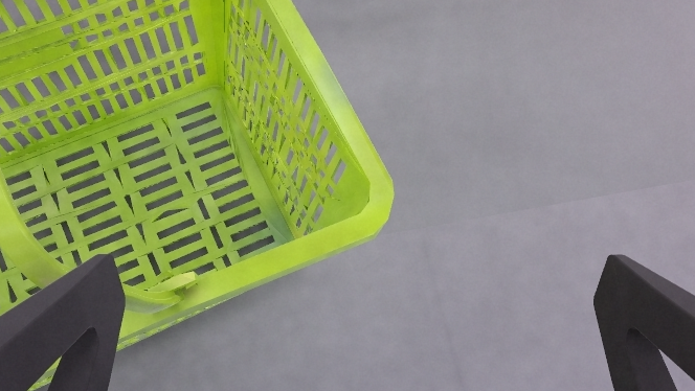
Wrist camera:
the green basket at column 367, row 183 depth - 34.0 centimetres
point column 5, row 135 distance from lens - 47.2 centimetres
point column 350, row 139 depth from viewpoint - 34.7 centimetres
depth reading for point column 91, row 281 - 11.1 centimetres
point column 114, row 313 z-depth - 12.2 centimetres
